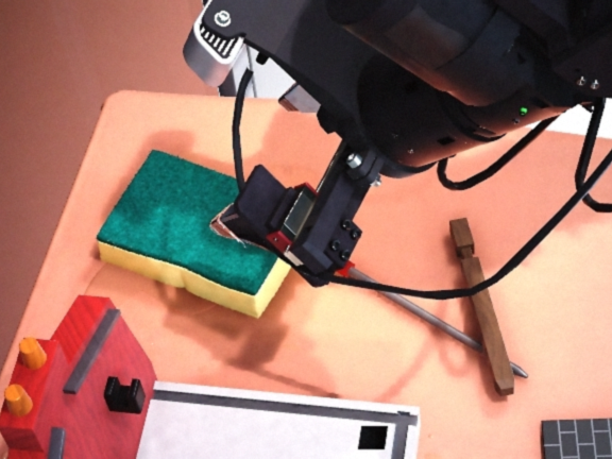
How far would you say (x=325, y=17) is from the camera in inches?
26.19

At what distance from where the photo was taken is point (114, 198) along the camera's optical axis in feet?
2.82

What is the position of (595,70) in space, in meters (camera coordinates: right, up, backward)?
(0.116, 0.063, -0.578)

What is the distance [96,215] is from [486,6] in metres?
0.35

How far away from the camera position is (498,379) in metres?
0.75

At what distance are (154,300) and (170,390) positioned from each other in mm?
130

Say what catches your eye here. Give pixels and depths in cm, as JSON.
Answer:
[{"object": "brown wooden bar", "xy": [498, 358], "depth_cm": 75.6}, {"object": "rod", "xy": [407, 303], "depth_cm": 79.2}]

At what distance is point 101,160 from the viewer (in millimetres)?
878

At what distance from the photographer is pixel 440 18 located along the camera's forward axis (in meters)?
0.57

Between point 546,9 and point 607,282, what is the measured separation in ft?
0.85

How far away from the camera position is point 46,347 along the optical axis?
1.804 feet

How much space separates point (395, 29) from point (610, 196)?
301 millimetres

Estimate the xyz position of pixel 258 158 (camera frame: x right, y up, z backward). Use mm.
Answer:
(-28, 42, -868)

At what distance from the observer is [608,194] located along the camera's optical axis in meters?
0.83

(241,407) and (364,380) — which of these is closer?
(241,407)

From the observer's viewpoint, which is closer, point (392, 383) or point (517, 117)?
point (517, 117)

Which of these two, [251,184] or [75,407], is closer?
[75,407]

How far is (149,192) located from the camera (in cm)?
82.7
